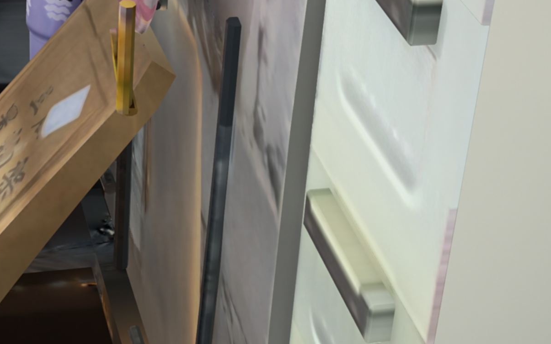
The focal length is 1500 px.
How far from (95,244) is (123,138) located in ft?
1.548

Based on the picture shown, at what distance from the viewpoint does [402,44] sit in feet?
2.810

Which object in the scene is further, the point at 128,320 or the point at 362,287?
the point at 128,320

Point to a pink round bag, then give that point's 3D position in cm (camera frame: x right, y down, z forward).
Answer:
[135, 3], at (-10.8, -13.0, 115.1)

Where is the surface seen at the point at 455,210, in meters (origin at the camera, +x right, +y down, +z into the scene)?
(0.097, 0.021, 0.811)

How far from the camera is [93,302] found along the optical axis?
1786 mm

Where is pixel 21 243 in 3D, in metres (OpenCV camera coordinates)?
(-0.238, 0.067, 1.400)

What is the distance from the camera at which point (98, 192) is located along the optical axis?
6.285 feet

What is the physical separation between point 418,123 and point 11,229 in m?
0.638

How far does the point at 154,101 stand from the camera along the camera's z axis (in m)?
1.356

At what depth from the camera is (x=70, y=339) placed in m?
1.725

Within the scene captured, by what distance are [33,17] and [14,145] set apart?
202mm

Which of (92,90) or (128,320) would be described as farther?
(128,320)

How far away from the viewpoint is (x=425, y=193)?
843mm

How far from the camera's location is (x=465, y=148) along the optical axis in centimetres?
78.8

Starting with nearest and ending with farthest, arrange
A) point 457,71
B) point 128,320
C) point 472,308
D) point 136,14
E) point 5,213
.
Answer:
1. point 457,71
2. point 472,308
3. point 136,14
4. point 5,213
5. point 128,320

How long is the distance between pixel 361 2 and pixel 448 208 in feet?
0.552

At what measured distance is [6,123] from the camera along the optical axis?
1.518 m
